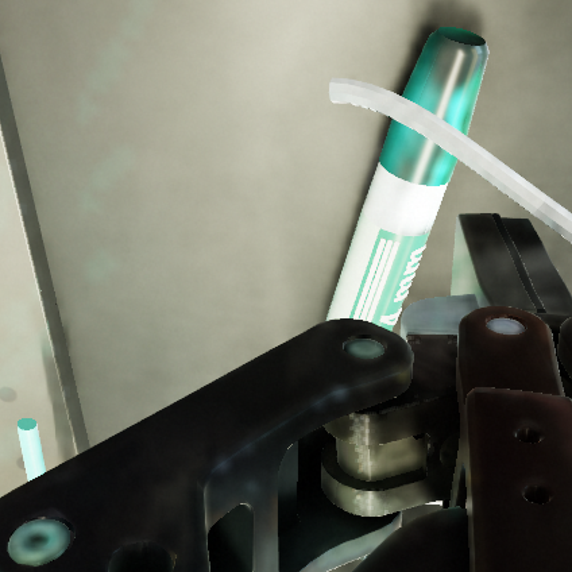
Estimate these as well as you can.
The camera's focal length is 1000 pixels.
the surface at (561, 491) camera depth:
9cm
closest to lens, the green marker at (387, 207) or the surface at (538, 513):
the surface at (538, 513)
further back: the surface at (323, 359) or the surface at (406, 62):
the surface at (406, 62)
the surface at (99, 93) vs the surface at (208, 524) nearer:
the surface at (208, 524)
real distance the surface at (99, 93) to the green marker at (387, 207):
8cm
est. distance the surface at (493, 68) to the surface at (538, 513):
17cm
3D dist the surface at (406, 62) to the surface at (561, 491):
16cm
